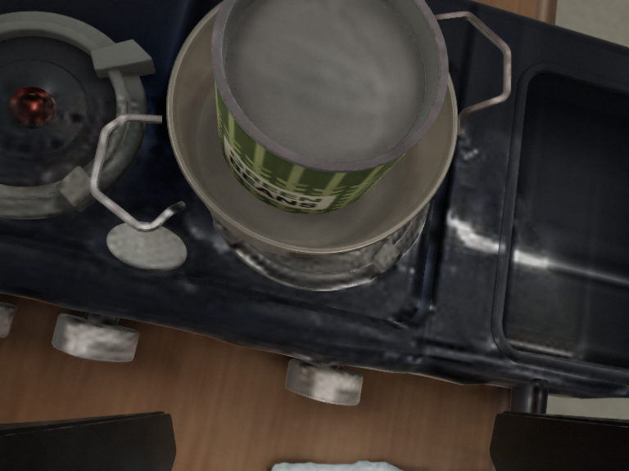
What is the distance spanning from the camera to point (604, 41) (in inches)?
9.04

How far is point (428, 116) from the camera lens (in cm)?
13.9

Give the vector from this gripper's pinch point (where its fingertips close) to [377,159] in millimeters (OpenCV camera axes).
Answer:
(12, -62, 22)

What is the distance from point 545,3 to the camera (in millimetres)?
283

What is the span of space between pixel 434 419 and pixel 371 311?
0.074 metres

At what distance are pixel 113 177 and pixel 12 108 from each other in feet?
0.131

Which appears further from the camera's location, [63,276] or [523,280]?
[523,280]

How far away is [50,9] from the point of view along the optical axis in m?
0.195

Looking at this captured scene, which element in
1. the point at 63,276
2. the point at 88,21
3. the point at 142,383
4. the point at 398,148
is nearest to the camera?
the point at 398,148

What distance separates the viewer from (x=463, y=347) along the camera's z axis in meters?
0.193

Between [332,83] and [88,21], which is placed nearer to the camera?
[332,83]

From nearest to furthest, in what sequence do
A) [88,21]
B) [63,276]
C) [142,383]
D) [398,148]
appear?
[398,148]
[63,276]
[88,21]
[142,383]

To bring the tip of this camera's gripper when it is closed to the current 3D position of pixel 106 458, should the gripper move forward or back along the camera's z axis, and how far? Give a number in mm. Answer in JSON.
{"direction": "back", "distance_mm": 34}

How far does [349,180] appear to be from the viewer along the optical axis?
143mm

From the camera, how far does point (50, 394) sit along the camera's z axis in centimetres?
21.0

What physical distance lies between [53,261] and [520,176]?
0.646 ft

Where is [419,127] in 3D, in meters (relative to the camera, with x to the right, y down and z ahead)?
(0.028, -0.028, 0.138)

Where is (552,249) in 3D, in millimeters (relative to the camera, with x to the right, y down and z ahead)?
(108, 6, 237)

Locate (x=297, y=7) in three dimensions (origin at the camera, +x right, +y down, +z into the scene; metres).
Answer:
(-0.005, -0.064, 0.148)

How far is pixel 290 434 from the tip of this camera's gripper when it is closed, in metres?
0.119

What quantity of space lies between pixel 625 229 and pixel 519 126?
3.23 inches

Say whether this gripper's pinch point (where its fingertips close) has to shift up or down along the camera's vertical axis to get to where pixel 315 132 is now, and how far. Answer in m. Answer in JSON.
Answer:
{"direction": "up", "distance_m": 0.070}

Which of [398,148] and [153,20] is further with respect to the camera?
[153,20]

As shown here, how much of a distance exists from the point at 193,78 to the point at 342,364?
0.112m

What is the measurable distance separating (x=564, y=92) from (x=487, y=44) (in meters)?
0.051

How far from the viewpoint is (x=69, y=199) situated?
0.173 m

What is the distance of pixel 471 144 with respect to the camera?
8.20 inches
